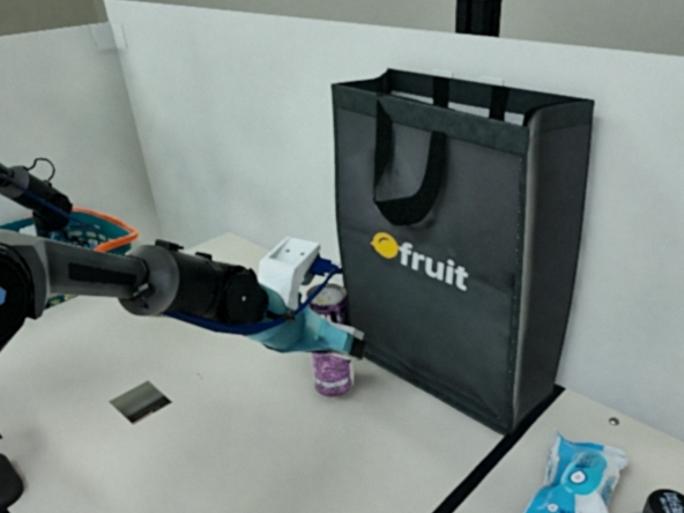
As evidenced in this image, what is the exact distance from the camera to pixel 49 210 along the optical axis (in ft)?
3.587

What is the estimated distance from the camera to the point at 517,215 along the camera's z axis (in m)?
0.589

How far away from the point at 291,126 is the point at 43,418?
579mm

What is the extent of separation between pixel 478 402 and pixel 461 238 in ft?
0.795

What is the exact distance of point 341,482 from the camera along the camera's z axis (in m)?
0.688

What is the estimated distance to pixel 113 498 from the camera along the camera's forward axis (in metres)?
0.692

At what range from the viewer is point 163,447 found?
2.485ft

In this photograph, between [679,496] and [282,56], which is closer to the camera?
[679,496]

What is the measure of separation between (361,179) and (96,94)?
845mm

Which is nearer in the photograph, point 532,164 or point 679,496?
point 679,496

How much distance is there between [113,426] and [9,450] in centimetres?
12.6

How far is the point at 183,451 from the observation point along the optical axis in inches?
29.52

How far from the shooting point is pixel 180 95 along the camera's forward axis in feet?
4.027

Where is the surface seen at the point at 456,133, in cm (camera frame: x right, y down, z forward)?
(11.7, -12.5, 60.1)

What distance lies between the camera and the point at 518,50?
67.4 cm

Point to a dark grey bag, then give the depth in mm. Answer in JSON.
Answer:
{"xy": [471, 230], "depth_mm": 643}

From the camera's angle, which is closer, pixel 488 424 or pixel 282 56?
pixel 488 424

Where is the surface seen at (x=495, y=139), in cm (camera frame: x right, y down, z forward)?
(14.8, -11.3, 56.7)
